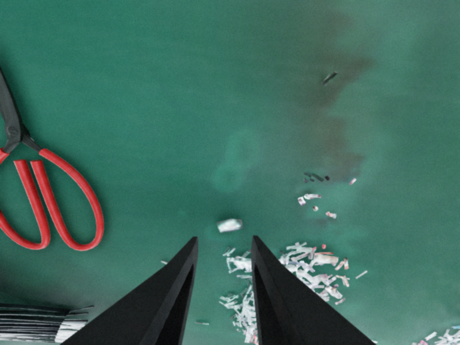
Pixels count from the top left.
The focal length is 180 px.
Distance the end effector must still advance to draw even with the red-handled scissors @ [11, 109]?
Answer: The approach depth from the fingertips to the red-handled scissors @ [11, 109] is about 2.4 centimeters.
Distance the end effector must still advance to draw even with the silver scrap @ [229, 223]?
Answer: The approach depth from the fingertips to the silver scrap @ [229, 223] is about 2.1 centimeters.
Distance the end effector must still advance to draw even with point [3, 338]?
Answer: The approach depth from the fingertips to point [3, 338] is about 0.7 centimeters.
Distance the end effector must still advance to draw even with point [2, 161]?
Answer: The approach depth from the fingertips to point [2, 161] is about 2.6 centimeters.
